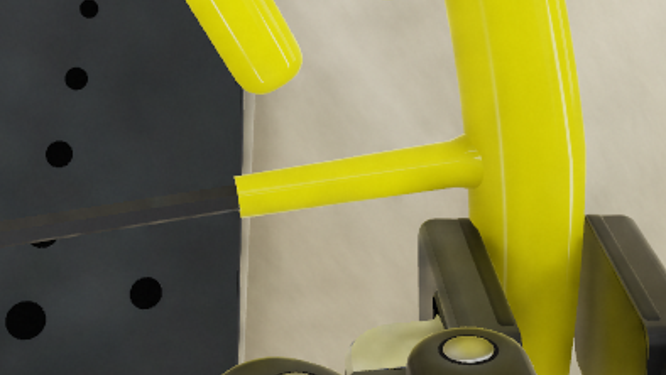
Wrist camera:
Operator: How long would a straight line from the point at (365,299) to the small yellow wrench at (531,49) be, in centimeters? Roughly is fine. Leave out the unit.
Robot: 23
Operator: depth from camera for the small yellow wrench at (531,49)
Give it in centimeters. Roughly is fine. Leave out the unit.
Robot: 15
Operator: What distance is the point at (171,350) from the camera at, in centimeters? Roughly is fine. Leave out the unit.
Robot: 31
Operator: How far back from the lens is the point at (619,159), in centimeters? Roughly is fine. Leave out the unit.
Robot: 39
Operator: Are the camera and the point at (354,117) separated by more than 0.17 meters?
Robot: yes
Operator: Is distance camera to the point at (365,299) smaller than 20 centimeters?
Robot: no
